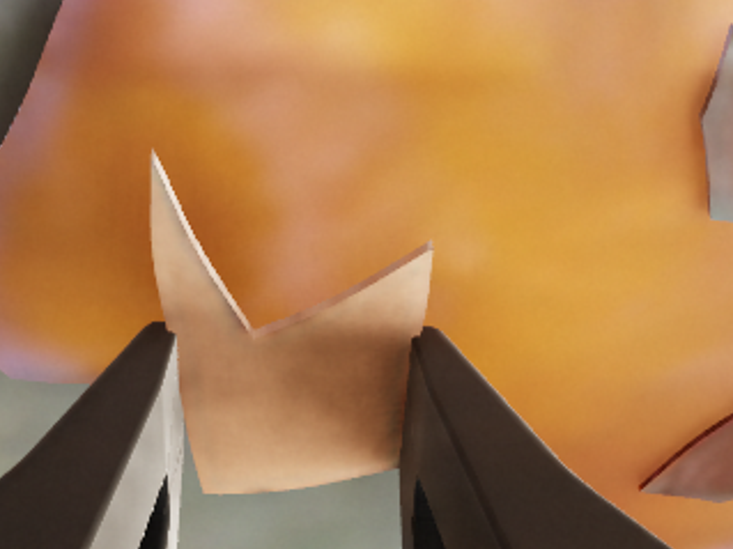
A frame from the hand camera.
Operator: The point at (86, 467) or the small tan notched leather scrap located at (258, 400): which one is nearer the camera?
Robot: The closer one is the point at (86, 467).
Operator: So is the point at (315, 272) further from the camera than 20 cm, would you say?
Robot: No
